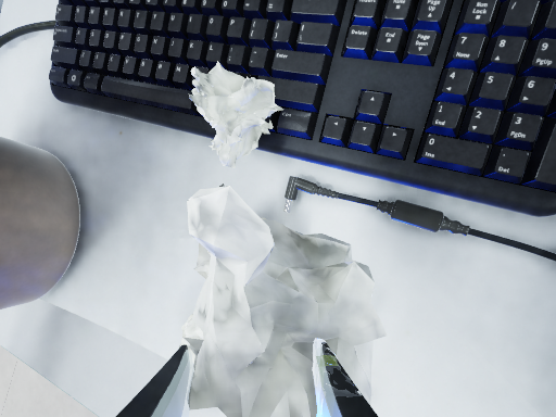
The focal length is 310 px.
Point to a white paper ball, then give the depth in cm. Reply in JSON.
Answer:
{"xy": [235, 124], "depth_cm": 19.7}

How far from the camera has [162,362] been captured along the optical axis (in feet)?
1.091

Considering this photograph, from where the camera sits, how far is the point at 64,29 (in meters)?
0.300

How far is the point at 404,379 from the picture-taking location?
7.97 inches

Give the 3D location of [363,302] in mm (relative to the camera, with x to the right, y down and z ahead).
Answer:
(29, 32, 106)

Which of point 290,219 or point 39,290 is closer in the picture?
point 290,219

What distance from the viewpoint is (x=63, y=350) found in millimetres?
383

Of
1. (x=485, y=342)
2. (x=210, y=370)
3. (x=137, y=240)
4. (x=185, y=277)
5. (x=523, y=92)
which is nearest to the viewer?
(x=210, y=370)

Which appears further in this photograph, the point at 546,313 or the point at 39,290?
the point at 39,290

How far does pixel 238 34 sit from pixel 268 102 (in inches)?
2.28

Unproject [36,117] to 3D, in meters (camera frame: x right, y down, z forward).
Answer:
(-0.270, -0.101, 0.349)

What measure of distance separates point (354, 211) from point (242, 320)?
0.155 m

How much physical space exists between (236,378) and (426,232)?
166mm

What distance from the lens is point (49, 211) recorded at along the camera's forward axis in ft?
0.913

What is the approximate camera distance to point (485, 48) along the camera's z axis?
179 mm

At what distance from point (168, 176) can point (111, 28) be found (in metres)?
0.143

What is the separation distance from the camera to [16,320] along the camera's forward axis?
417 millimetres

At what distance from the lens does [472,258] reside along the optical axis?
0.195 m
